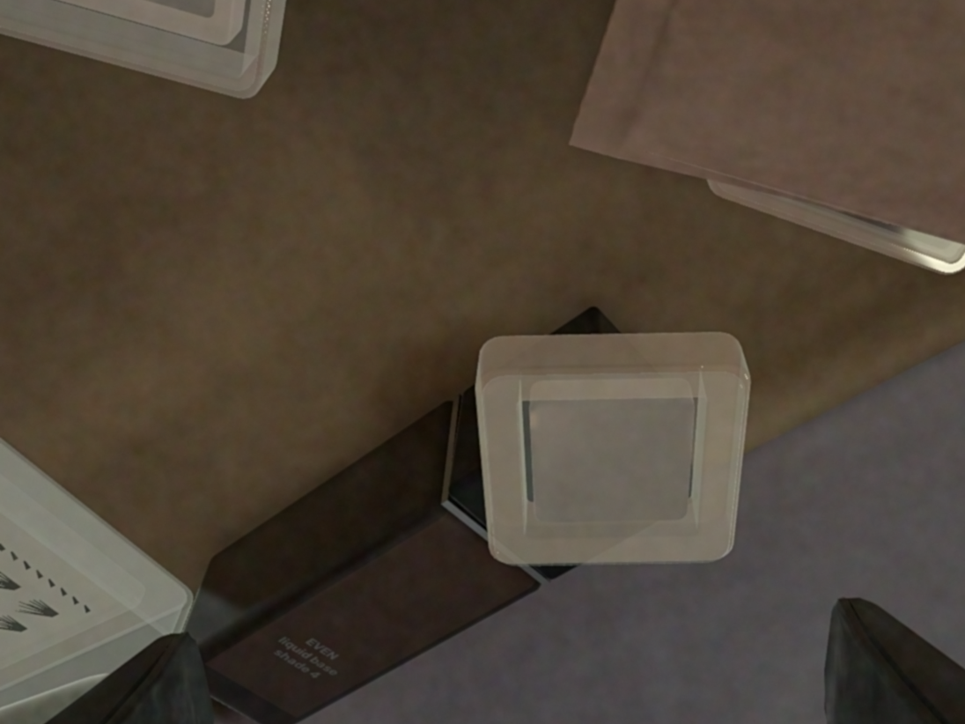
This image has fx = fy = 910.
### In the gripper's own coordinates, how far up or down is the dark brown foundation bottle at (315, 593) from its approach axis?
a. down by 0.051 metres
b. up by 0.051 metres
a

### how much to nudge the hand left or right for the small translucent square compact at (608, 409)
Right by 0.015 metres.

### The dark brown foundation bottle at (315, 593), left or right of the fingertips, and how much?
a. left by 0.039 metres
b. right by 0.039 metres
a

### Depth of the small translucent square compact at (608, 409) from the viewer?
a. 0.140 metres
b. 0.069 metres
a

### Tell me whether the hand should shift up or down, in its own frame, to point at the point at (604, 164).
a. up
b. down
a

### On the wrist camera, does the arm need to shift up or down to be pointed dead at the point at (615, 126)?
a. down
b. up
b

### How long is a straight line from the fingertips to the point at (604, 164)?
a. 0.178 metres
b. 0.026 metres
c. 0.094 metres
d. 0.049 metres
c

